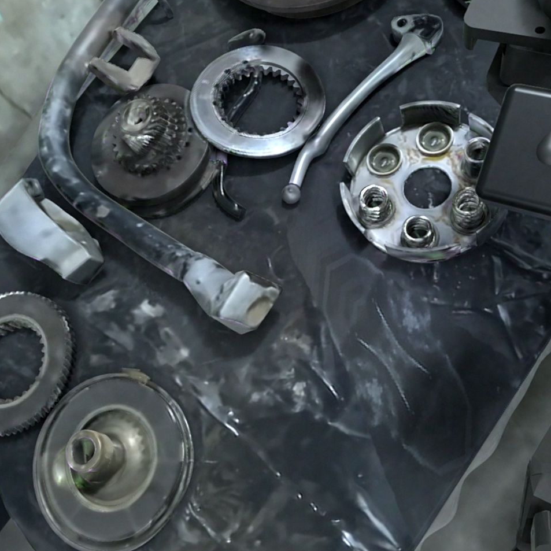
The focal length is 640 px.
Operator: Checking: how far is the grey pulley plate at (137,469) from point (421,317) in meters?
Robot: 0.209
Operator: What distance separates the grey steel gear wheel at (21,308) from point (400,433) in meters?
Robot: 0.284
Operator: What's the spatial distance between the silver clutch plate at (451,111) and the silver clutch ring at (206,92) in meters?
Robot: 0.175
Operator: How far is it from point (37,537) over to point (364,414) in meters?
Robot: 0.233
Operator: what depth is the silver clutch ring at (206,92) at
(in meters)
Robot: 0.467
Operator: Depth estimate for point (364,414), please. (in meters)
Robot: 0.390
Operator: Check whether the distance from the camera to the silver clutch plate at (451,111) exceeds 0.8 metres.
Robot: No
